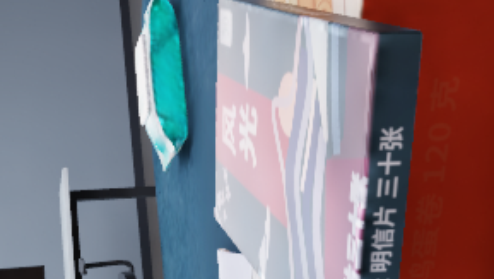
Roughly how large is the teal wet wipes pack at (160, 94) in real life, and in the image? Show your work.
Actual size ≈ 21.1 cm
Opposite edges: (151, 0), (169, 171)
Size in pixels = √((169 - 151)² + (171 - 0)²) = 172 px
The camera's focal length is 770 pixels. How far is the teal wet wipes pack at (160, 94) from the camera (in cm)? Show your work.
Depth = focal length · actual size / size in pixels = 770 · 21.1 / 172 = 94.5 cm
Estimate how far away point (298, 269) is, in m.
0.238
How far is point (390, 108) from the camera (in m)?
0.183
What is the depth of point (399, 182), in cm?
18.9
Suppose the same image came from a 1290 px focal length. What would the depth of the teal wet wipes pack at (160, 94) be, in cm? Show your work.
Depth = focal length · actual size / size in pixels = 1290 · 21.1 / 172 = 158.3 cm
